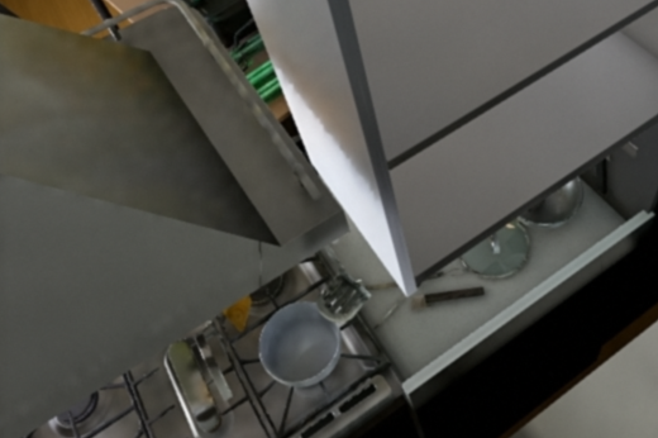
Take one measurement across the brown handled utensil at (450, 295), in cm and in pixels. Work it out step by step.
Physical size ≈ 17.0 cm
Edges: (411, 304), (483, 288)
Size in pixels = √((483 − 411)² + (304 − 288)²) = 74 px
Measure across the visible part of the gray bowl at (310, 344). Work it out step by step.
Physical size ≈ 18.1 cm
Edges: (271, 318), (329, 373)
Size in pixels = √((329 − 271)² + (373 − 318)²) = 80 px
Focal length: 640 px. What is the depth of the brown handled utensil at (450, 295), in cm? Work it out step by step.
Distance = focal length × physical size ÷ size in pixels = 640 × 17.0 ÷ 74 = 147.0 cm
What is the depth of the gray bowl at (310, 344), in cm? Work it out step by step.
Distance = focal length × physical size ÷ size in pixels = 640 × 18.1 ÷ 80 = 144.8 cm
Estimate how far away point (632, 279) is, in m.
1.870
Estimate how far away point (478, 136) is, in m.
1.093
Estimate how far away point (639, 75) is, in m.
1.132
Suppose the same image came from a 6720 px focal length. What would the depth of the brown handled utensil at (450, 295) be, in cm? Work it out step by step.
Distance = focal length × physical size ÷ size in pixels = 6720 × 17.0 ÷ 74 = 1543.8 cm
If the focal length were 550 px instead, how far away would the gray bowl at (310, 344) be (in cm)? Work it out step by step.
Distance = focal length × physical size ÷ size in pixels = 550 × 18.1 ÷ 80 = 124.4 cm
